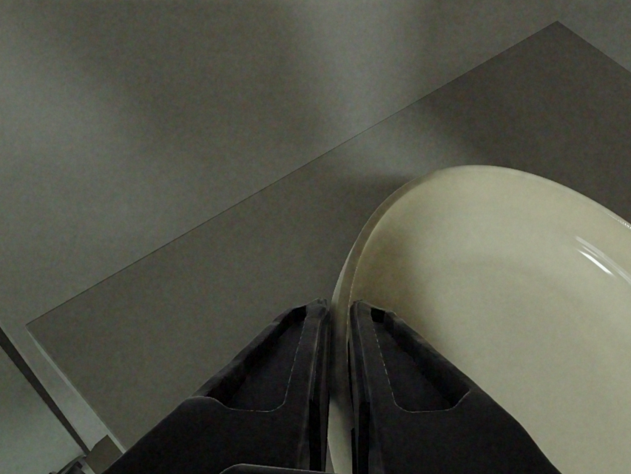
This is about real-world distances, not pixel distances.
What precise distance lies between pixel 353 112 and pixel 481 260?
0.090 metres

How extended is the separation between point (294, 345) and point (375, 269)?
0.156 feet

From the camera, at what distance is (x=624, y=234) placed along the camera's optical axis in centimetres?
13.9

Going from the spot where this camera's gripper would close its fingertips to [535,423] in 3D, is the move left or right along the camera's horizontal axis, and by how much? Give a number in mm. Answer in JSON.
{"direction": "right", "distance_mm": 55}

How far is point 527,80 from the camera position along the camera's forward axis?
0.315 m

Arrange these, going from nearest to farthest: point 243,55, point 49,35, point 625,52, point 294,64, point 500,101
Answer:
point 49,35 < point 243,55 < point 294,64 < point 500,101 < point 625,52

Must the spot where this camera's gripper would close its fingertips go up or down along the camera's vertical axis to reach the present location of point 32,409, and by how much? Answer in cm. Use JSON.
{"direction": "down", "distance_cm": 4.5}

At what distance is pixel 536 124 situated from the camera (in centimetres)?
27.9

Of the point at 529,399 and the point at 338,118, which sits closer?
the point at 529,399

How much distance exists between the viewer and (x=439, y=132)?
0.236m

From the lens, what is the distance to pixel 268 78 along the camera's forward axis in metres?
0.122

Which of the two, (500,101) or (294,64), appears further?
(500,101)

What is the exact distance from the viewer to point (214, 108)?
114mm

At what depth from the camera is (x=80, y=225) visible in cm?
10.8

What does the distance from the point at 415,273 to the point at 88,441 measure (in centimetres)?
22.2

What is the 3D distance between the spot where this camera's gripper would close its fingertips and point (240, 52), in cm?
7.0

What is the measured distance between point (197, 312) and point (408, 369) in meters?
0.089

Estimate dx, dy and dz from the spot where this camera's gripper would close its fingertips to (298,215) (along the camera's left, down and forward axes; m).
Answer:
(0.012, -0.028, 0.071)

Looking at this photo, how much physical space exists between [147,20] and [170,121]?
28 mm

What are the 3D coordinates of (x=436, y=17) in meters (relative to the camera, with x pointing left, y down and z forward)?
(-0.054, -0.097, 0.182)

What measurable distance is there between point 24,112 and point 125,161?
0.092ft

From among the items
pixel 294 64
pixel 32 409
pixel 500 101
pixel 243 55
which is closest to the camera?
pixel 243 55

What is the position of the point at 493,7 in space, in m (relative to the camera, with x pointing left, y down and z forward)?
(-0.102, -0.131, 0.233)

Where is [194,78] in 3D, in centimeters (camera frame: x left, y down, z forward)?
(2.8, -3.7, 10.0)

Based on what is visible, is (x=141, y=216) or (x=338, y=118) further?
(x=338, y=118)

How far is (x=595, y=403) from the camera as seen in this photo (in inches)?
4.78

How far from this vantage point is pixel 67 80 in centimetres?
7.8
